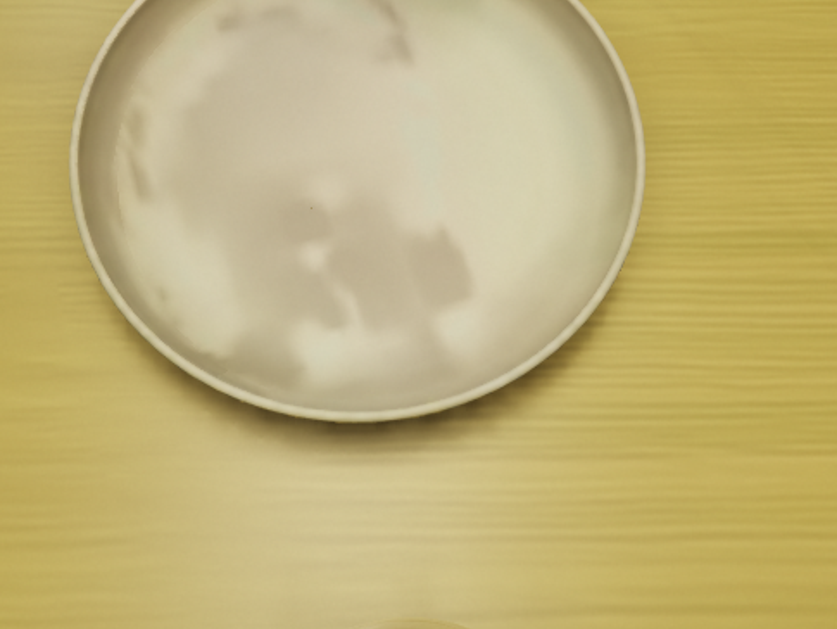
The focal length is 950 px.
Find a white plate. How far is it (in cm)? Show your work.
Position in the image: (363, 158)
Endpoints: (69, 165), (645, 165)
Size in pixels = 645 - 69 = 576 px
Physical size ≈ 21.3 cm
Distance from the camera = focal length × physical size / size in pixels = 950 × 21.3 / 576 = 35.1 cm
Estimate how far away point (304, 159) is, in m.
0.375
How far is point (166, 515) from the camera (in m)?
0.323
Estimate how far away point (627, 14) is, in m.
0.409
